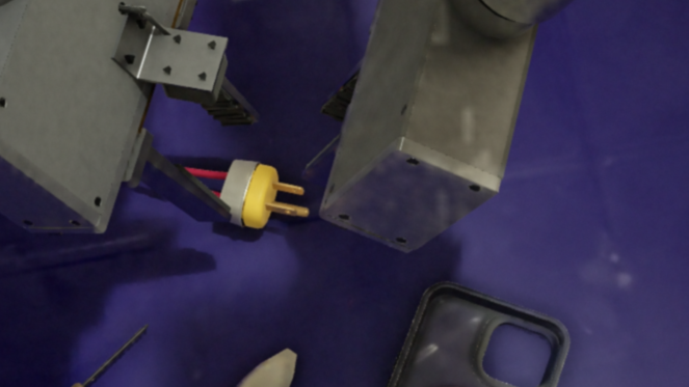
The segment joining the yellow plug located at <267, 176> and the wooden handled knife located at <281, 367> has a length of 4 inches.
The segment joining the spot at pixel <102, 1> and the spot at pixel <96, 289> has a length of 7 inches.
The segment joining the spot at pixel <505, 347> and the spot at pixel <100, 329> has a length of 8 inches.
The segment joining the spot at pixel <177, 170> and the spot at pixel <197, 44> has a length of 3 inches.
